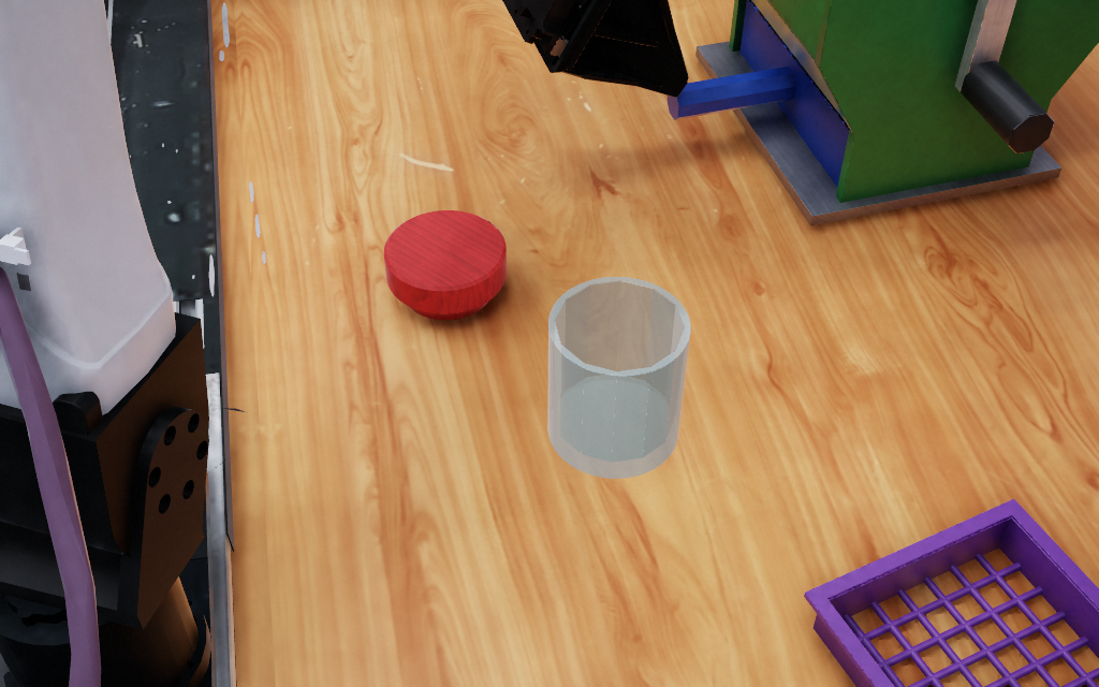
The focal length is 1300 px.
How big is the clear cylindrical container located at (x=607, y=357) along its longest side?
Approx. 8.8 cm.
Work out which of the sieve located at (x=908, y=561) and the stopper located at (x=444, y=265) is closer to the camera.
The sieve.
How wide does the hand have to open to take the stopper located at (x=444, y=265)?
Approx. 5.8 cm.
How wide does the hand have to open to take the clear cylindrical container located at (x=607, y=357)?
Approx. 5.8 cm.
